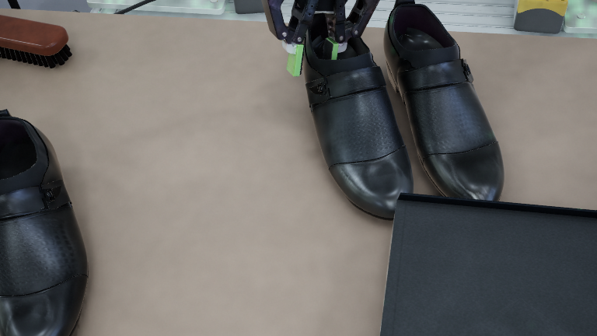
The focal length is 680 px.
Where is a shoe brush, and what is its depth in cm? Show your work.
Pixel: (25, 42)
Edge pixels: (30, 63), (38, 21)
Apparent size = √((38 - 30)² + (63 - 21)²) = 43 px
Real size ≈ 5.8 cm
Distance from the camera = focal length × real size / apparent size = 680 × 5.8 / 43 = 91.7 cm
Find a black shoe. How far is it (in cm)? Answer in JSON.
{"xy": [440, 119], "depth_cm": 71.9}
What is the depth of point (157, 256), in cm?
70.2
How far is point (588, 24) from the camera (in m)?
1.084
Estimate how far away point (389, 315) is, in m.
0.528
